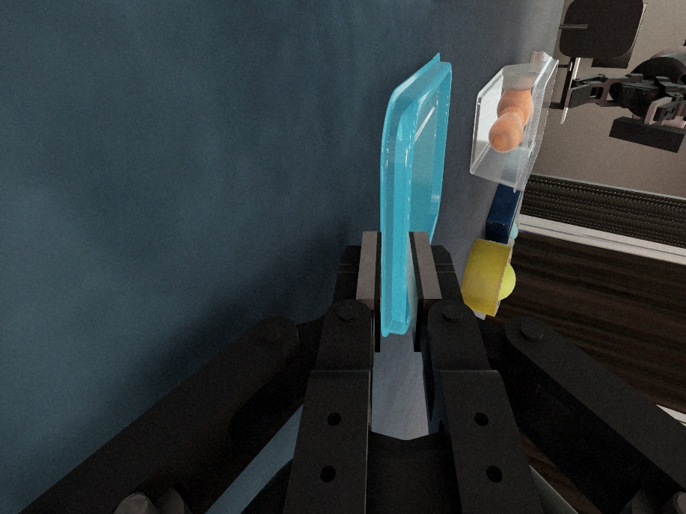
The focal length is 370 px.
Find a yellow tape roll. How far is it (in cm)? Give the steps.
Position in the image: (485, 284)
Endpoints: (476, 310), (493, 242)
Apparent span = sqrt((493 - 476)**2 + (310 - 242)**2) = 70 px
Real span ~ 9.9 cm
Distance from the camera = focal length * real span / apparent span = 370 * 9.9 / 70 = 52.3 cm
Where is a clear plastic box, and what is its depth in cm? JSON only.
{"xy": [526, 107], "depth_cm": 31.5}
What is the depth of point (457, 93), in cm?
28.4
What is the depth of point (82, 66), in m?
0.068
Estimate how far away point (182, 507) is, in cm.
6.5
